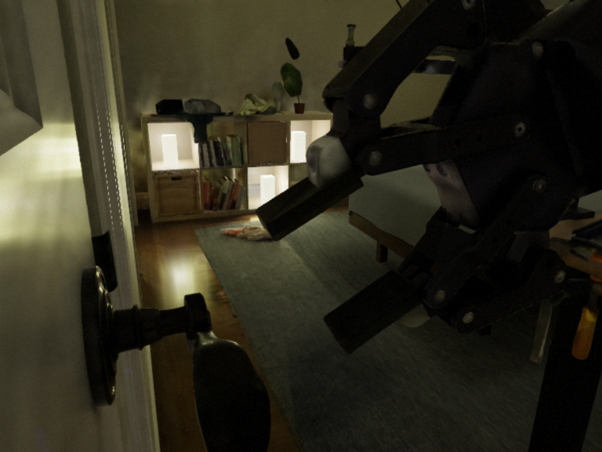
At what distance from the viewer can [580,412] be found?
0.82 m

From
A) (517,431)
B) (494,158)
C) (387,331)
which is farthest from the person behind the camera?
(387,331)

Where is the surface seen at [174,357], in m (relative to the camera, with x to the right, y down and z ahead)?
(-0.489, 0.508, 1.708)

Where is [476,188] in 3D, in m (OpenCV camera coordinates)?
(0.069, -0.014, 0.171)

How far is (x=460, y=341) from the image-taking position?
181.0cm

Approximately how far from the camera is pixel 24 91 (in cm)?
13.7

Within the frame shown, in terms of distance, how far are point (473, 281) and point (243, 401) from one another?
0.12 m

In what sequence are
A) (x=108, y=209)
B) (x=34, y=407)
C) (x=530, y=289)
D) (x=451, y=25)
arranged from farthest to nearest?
(x=108, y=209)
(x=530, y=289)
(x=451, y=25)
(x=34, y=407)

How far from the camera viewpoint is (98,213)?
264mm

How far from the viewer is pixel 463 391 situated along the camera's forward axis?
4.994 ft

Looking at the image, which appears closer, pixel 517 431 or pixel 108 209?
pixel 108 209

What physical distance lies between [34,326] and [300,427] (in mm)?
1393

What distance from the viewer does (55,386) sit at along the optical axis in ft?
0.39

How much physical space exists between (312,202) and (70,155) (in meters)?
0.12

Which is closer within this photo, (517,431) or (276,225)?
(276,225)

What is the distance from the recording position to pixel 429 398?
1.49m

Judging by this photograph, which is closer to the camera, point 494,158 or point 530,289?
point 494,158

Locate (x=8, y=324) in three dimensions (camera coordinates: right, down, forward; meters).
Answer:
(-0.057, 0.019, 0.086)

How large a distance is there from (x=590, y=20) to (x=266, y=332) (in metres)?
1.81

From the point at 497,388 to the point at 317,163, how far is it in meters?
1.65

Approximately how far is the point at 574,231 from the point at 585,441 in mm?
914

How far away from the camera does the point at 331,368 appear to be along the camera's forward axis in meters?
1.64

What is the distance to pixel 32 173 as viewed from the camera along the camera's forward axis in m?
0.12
